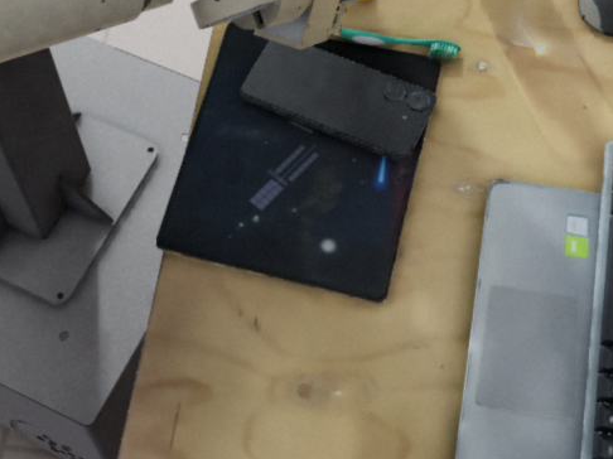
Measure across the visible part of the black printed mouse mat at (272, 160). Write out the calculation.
Real size ≈ 21.4 cm
Edges: (190, 133), (407, 206)
Size in the image = √((407 − 190)² + (206 − 133)²) = 229 px
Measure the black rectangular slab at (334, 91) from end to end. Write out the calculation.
Real size ≈ 17.3 cm
Edges: (256, 60), (422, 126)
Size in the image = √((422 − 256)² + (126 − 60)²) = 179 px
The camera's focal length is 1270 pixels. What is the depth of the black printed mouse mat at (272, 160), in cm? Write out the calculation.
Distance = focal length × real size / size in the image = 1270 × 21.4 / 229 = 118.7 cm
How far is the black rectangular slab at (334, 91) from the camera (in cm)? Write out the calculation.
Distance = focal length × real size / size in the image = 1270 × 17.3 / 179 = 122.7 cm
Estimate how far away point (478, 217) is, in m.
1.133
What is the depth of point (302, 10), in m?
0.939
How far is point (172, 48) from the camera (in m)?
2.162
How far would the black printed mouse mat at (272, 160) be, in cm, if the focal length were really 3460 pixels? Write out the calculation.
Distance = focal length × real size / size in the image = 3460 × 21.4 / 229 = 323.3 cm
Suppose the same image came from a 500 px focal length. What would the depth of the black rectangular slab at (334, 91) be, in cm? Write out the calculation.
Distance = focal length × real size / size in the image = 500 × 17.3 / 179 = 48.3 cm
